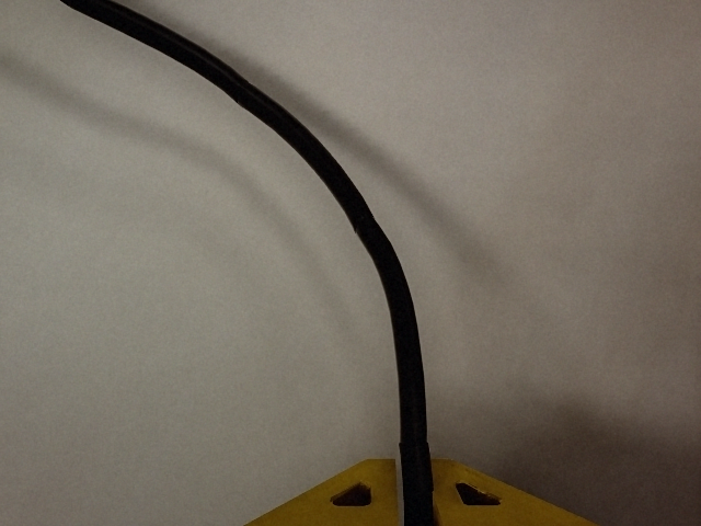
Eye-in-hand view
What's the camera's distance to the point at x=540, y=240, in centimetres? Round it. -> In this image, the depth of the point at x=540, y=240 is roughly 13 centimetres.
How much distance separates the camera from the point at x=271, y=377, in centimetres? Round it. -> The range from the camera to the point at x=271, y=377 is 13 centimetres.
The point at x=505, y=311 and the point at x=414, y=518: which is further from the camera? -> Comparing the point at x=414, y=518 and the point at x=505, y=311, the more distant object is the point at x=505, y=311.
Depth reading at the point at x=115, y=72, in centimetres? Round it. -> From the viewpoint of this photo, the point at x=115, y=72 is 13 centimetres away.
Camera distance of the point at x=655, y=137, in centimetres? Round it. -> Relative to the camera, the point at x=655, y=137 sits at a depth of 13 centimetres.
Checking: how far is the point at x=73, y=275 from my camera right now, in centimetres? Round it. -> Relative to the camera, the point at x=73, y=275 sits at a depth of 13 centimetres.
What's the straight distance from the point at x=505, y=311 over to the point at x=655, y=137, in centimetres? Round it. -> Going straight from the point at x=505, y=311 to the point at x=655, y=137 covers 5 centimetres.
